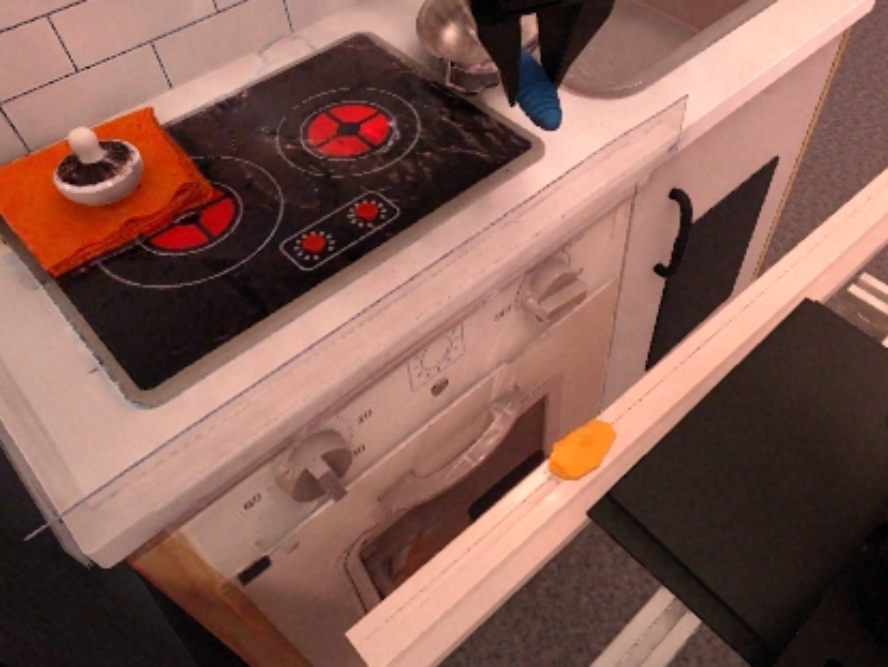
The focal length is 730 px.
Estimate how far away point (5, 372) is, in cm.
36.3
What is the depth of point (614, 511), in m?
0.310
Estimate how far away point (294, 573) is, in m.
0.458
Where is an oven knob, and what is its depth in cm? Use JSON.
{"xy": [316, 470], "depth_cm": 37.6}
